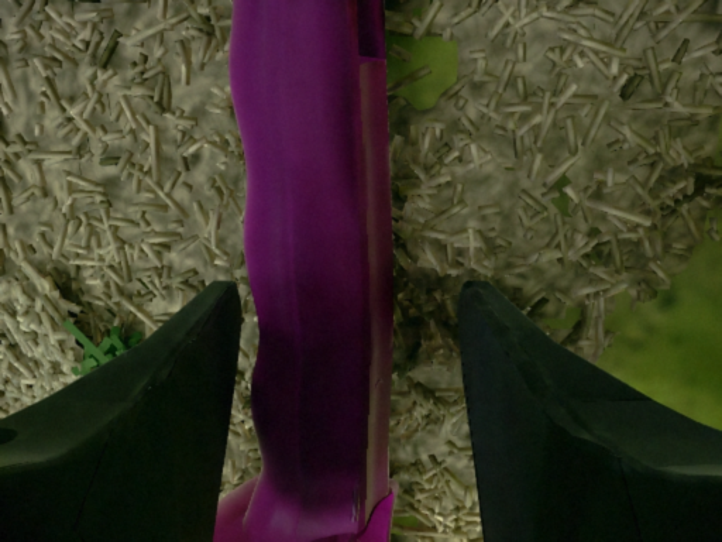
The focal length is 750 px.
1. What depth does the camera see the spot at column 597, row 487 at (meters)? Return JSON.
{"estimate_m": 0.076}
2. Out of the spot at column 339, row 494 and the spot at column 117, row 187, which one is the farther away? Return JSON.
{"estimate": "spot at column 117, row 187"}
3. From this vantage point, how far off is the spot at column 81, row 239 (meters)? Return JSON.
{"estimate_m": 0.169}
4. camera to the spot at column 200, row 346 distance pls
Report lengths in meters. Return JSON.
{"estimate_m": 0.122}
